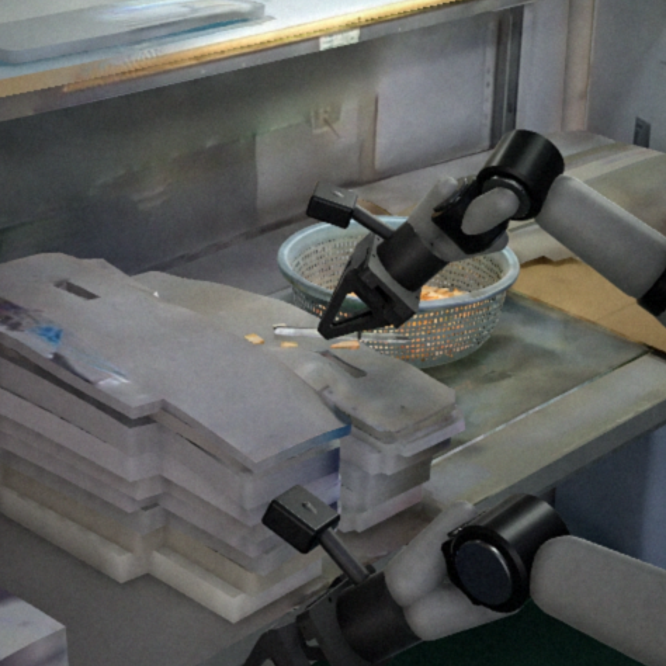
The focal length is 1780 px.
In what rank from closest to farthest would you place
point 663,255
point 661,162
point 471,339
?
1. point 663,255
2. point 471,339
3. point 661,162

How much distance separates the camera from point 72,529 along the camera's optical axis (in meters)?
1.60

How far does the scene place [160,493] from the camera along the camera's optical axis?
153.7cm

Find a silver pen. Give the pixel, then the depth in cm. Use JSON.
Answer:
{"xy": [405, 339], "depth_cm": 169.6}

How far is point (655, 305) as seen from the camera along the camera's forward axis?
156.1 centimetres

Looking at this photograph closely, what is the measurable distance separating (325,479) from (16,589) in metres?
0.30

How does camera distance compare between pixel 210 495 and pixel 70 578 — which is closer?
pixel 210 495

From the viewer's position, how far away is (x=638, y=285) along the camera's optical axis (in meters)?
1.56

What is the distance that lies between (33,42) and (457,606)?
2.439 ft

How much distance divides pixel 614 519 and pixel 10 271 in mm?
1387

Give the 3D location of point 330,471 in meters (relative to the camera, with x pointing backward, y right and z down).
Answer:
(-1.499, -0.002, 0.117)

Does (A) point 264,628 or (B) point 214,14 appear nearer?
(A) point 264,628

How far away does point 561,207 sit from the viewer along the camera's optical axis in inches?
60.99

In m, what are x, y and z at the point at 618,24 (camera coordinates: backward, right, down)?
(-2.570, 0.414, -0.446)

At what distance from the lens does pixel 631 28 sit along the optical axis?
8.329 feet

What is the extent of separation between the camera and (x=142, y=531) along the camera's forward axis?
154.3cm

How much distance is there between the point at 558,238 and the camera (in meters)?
1.57

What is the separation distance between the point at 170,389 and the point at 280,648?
32.4cm
